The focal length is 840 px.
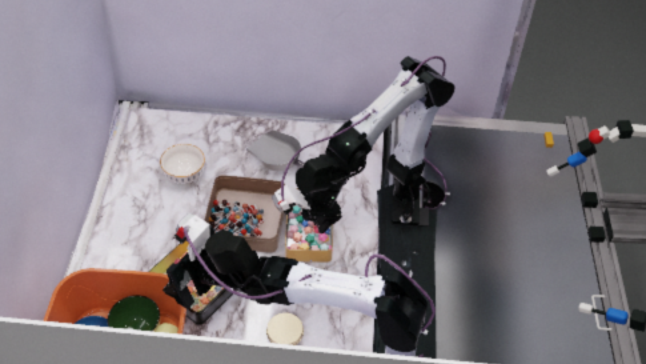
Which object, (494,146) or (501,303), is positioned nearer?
(501,303)

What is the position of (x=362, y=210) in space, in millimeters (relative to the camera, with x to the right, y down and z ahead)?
(103, 72, 2153)

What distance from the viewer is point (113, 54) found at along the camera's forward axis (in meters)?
2.299

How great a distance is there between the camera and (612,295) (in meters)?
2.007

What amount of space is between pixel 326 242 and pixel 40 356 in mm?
1126

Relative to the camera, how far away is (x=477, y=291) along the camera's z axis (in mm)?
2001

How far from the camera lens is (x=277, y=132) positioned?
2.282 m

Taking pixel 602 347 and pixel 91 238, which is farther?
pixel 91 238

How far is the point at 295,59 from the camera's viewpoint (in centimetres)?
226.0

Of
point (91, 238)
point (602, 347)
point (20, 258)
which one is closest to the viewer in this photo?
point (20, 258)

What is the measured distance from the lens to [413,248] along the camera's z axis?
2.076m

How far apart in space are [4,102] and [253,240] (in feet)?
2.188

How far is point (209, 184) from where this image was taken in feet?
7.194

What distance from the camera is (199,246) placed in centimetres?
159.4

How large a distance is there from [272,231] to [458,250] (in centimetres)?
46.7

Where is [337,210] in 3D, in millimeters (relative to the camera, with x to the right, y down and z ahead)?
(34, 64, 1914)

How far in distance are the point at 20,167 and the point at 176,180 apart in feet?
1.655

